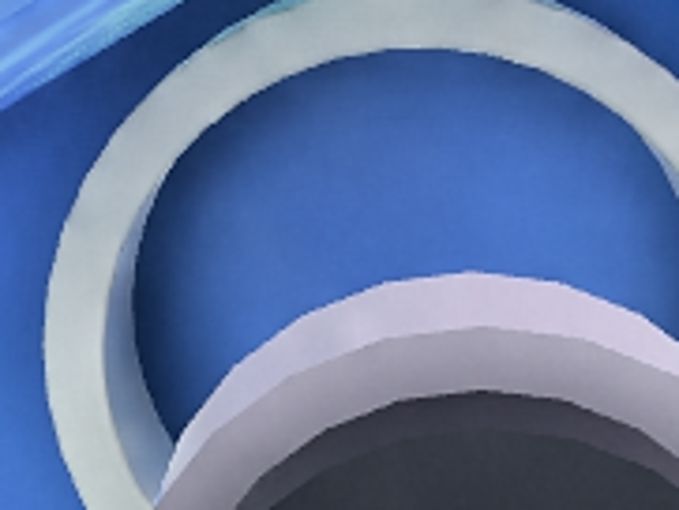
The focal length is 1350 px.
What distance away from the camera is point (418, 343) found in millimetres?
91

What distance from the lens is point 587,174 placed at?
167 millimetres

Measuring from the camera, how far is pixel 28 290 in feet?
0.568

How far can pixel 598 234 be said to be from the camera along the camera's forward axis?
16.9cm

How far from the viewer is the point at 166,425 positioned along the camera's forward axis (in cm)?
17.8

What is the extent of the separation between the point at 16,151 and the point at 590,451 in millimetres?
102

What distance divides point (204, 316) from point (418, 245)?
0.029 metres

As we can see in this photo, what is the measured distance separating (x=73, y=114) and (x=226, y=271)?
27 mm

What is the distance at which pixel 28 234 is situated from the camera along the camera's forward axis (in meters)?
0.171

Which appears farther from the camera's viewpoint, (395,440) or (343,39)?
(343,39)

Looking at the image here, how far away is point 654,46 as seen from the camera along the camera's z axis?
162 mm

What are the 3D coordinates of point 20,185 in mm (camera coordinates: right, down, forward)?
(-40, -9, 170)

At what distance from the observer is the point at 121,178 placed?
5.91 inches

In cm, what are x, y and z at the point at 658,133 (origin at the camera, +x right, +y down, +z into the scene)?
(3.5, -1.3, 14.7)

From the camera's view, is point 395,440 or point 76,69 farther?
point 76,69

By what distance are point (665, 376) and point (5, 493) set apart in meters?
0.113
